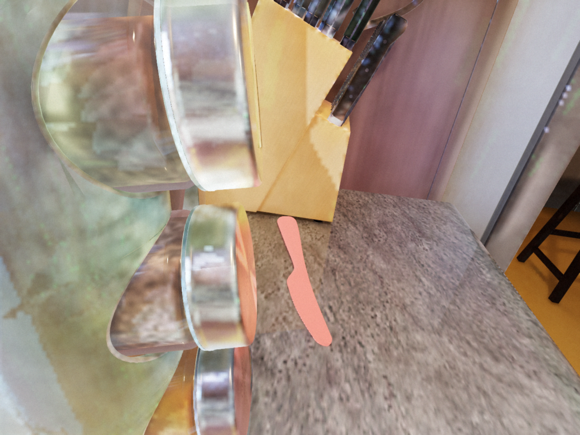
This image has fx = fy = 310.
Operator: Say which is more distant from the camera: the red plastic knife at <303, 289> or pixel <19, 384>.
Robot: The red plastic knife at <303, 289> is more distant.
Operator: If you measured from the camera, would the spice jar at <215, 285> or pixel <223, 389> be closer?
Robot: The spice jar at <215, 285>, I think.
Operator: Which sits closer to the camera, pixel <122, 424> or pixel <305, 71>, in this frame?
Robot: Pixel <122, 424>, I think.
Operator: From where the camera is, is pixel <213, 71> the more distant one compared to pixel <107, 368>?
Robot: no
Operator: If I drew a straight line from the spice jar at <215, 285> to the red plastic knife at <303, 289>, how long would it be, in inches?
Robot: Looks like 8.0 inches.
